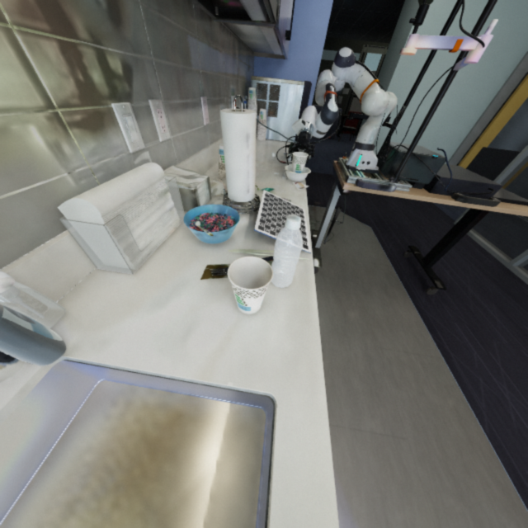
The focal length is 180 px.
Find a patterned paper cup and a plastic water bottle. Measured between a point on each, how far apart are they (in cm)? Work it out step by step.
Patterned paper cup: pixel (257, 280), depth: about 41.6 cm
Plastic water bottle: pixel (289, 238), depth: about 36.5 cm
Difference in the image plane: about 11.1 cm
Depth difference = 41.6 - 36.5 = 5.1 cm
Straight-line distance = sqrt(difference in the image plane^2 + depth difference^2) = sqrt(11.1^2 + 5.1^2) = 12.2 cm
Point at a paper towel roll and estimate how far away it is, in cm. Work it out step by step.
Position in the image: (244, 191)
Edge pixels: (224, 155), (255, 155)
Span in the image = 255 - 224 = 31 px
Physical span: about 10.9 cm
Depth = focal length * physical span / span in the image = 180 * 10.9 / 31 = 63.3 cm
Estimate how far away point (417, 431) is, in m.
0.950
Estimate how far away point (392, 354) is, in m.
1.230
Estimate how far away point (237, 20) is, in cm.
88.4
